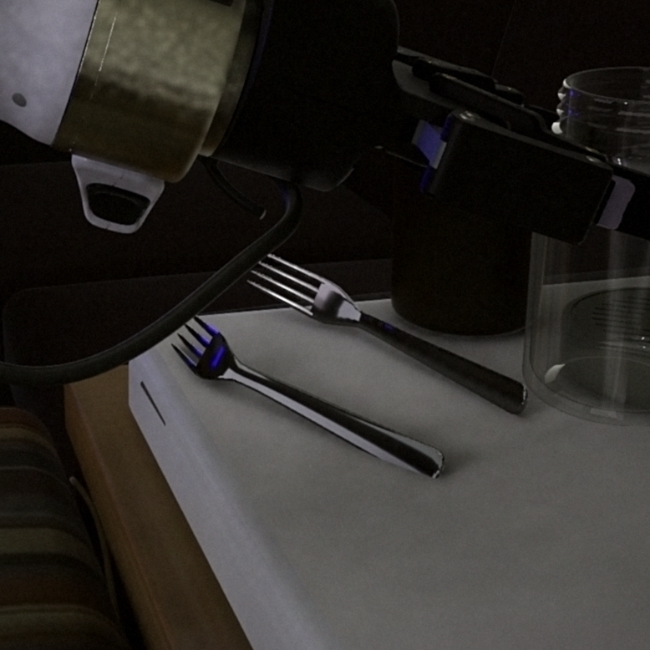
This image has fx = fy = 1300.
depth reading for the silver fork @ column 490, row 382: 62.1 cm
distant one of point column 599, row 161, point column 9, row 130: point column 9, row 130
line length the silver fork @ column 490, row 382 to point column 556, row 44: 93.6 cm
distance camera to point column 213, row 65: 41.6 cm
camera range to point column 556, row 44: 147.2 cm
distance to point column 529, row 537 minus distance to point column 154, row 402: -13.2 cm
